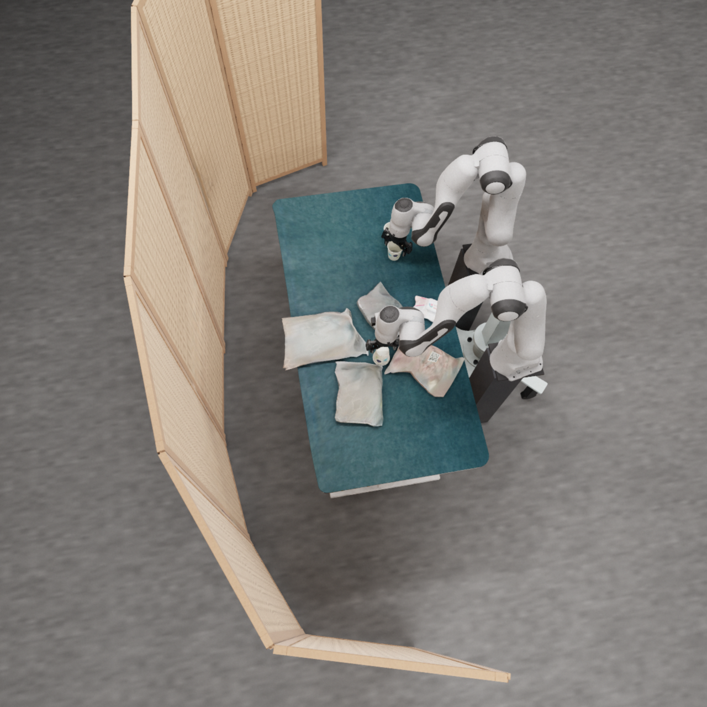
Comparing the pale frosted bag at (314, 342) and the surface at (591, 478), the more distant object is the surface at (591, 478).
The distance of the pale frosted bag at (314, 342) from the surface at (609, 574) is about 1.84 m.
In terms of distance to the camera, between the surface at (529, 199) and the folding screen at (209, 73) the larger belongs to the surface at (529, 199).
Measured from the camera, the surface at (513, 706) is 2.86 m away.
